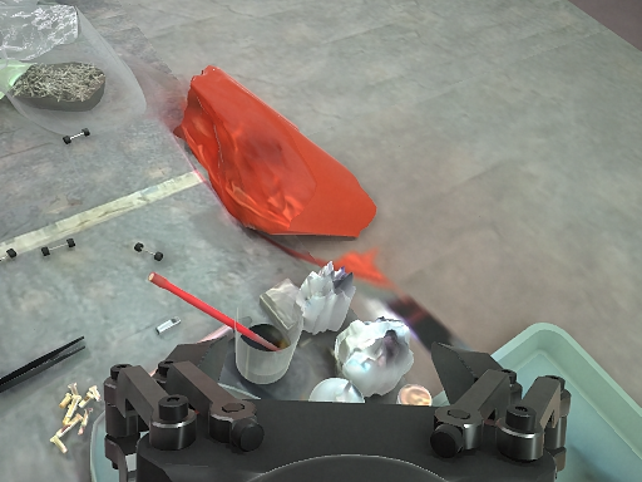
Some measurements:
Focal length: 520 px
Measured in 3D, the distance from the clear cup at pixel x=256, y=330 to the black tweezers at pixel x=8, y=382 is 20.5 cm.
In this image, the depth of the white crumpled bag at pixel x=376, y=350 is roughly 44.5 cm.
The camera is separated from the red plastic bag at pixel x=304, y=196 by 54.6 cm.
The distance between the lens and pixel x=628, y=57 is 92.1 cm.
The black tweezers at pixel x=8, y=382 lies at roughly 42.6 cm from the camera.
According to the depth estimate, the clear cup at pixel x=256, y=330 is 47.7 cm from the camera.
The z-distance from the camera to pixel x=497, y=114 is 76.1 cm.
